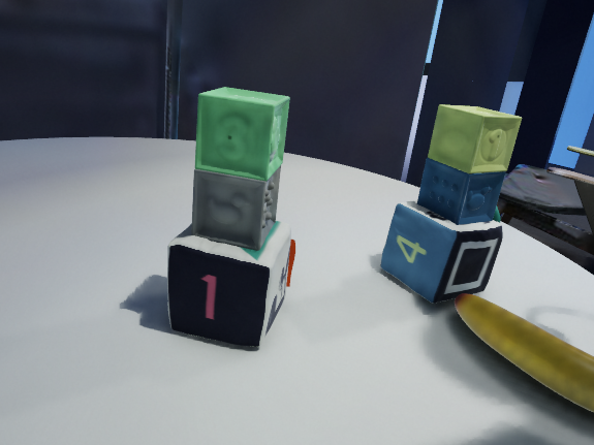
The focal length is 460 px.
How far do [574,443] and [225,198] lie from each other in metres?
0.287

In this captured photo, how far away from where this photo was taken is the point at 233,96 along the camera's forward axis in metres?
0.332

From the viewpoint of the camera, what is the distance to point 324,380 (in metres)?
0.343

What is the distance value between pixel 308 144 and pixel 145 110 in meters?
0.684

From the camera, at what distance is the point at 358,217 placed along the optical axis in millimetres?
652

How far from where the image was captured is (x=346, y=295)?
454 mm

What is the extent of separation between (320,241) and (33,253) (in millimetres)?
307

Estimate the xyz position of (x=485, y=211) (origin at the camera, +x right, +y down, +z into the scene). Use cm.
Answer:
(18.6, -1.2, 46.5)

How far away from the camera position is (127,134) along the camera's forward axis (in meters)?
1.096

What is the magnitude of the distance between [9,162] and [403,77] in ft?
5.868

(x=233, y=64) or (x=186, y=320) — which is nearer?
(x=186, y=320)

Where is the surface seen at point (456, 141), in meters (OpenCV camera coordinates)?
(0.149, -0.076, 0.434)

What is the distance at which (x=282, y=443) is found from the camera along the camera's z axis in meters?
0.288

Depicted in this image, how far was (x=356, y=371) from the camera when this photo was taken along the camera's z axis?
0.357m

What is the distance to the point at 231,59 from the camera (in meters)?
1.225

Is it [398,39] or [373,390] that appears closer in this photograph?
[373,390]

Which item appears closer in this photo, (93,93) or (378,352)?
(378,352)
